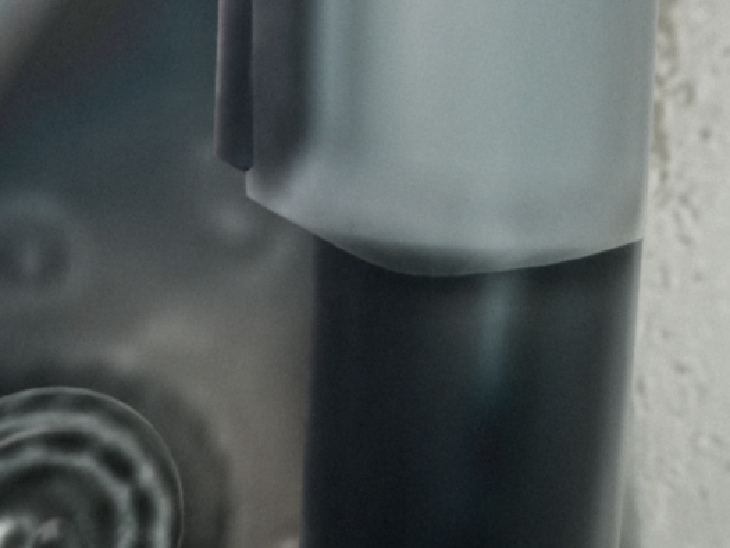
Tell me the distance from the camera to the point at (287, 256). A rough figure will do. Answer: approx. 13 cm
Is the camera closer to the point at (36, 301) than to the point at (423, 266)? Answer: nope
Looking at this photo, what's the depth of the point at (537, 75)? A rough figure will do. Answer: approx. 6 cm
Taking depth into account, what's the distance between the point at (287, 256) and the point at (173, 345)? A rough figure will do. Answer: approx. 2 cm
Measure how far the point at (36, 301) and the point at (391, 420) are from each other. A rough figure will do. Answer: approx. 6 cm
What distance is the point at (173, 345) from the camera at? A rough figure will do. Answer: approx. 13 cm
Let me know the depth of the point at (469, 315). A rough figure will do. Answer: approx. 7 cm
